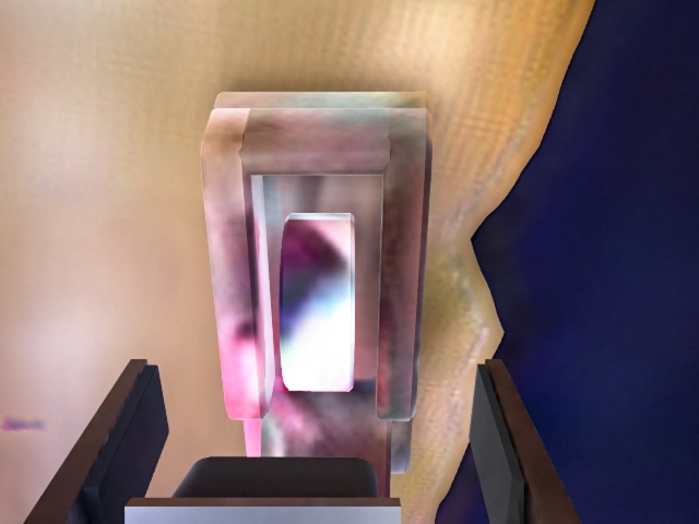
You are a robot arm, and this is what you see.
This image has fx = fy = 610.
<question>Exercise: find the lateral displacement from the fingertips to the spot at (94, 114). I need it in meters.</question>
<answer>0.072 meters to the left</answer>
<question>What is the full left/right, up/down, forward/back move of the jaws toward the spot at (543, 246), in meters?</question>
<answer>0.075 meters to the right / 0.015 meters up / 0.061 meters forward</answer>
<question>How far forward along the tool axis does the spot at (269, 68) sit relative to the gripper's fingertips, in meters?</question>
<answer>0.067 meters</answer>
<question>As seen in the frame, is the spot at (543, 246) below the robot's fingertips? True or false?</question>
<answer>false</answer>
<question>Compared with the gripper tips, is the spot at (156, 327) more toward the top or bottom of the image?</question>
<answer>top</answer>
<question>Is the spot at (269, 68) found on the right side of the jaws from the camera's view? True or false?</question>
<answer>false</answer>
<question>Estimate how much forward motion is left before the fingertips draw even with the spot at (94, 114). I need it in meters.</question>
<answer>0.067 meters</answer>
